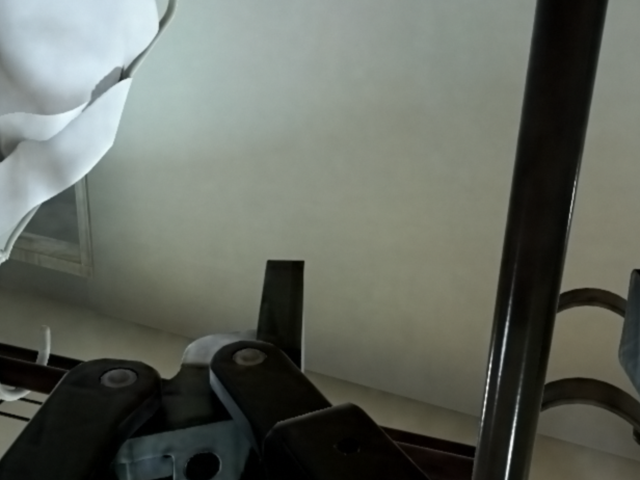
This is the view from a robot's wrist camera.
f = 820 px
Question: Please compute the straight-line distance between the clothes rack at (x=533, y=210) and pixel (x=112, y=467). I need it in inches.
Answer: Approx. 6.4 in

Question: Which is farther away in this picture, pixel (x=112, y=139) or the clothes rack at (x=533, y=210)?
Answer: Pixel (x=112, y=139)

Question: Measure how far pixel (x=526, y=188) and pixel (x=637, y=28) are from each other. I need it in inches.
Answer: Approx. 75.2 in

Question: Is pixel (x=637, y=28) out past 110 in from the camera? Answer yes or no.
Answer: No

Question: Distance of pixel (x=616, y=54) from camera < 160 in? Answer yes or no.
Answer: Yes

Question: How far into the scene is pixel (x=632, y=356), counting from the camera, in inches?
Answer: Approx. 6.4 in

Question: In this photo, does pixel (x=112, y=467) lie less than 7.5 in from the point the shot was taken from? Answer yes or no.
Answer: Yes

